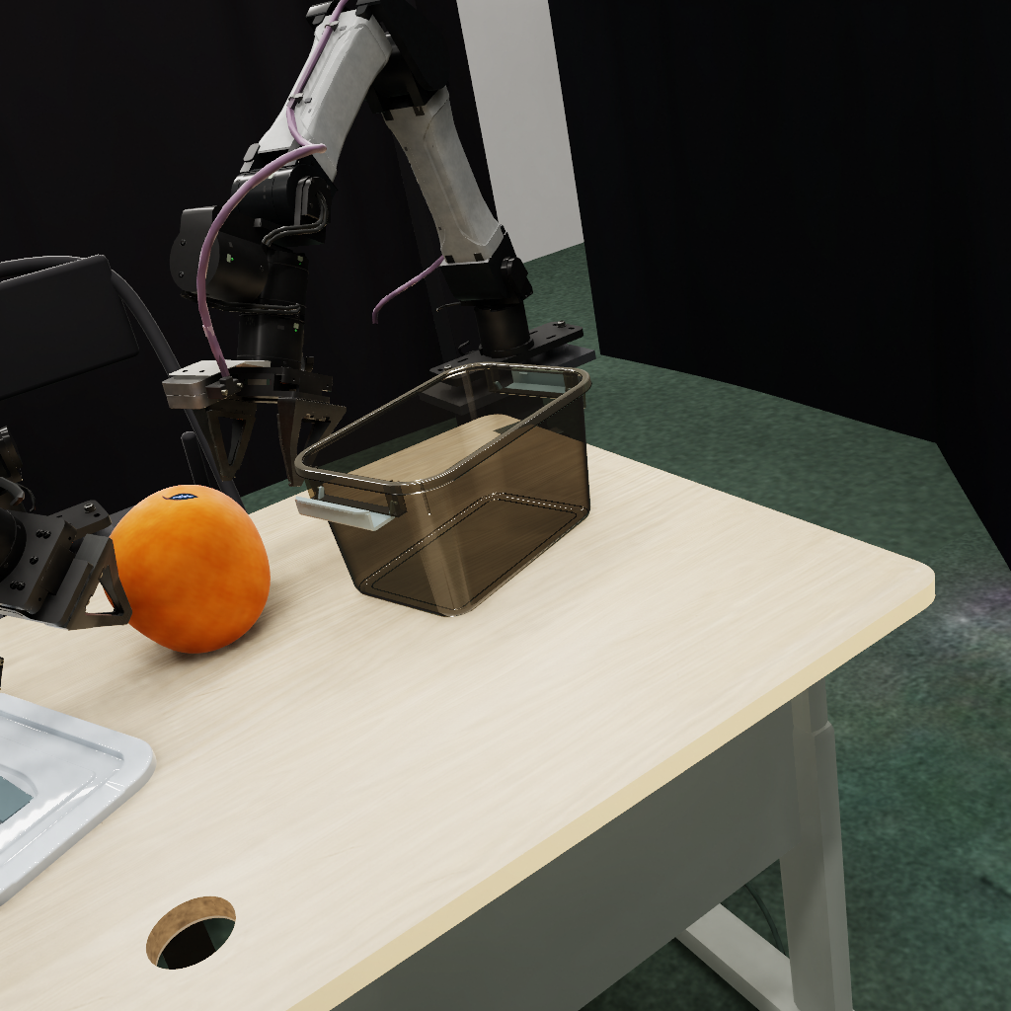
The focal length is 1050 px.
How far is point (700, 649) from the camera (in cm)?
72.6
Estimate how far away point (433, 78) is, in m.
1.071
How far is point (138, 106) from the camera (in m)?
2.328
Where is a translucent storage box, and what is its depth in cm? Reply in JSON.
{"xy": [477, 506], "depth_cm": 80.0}
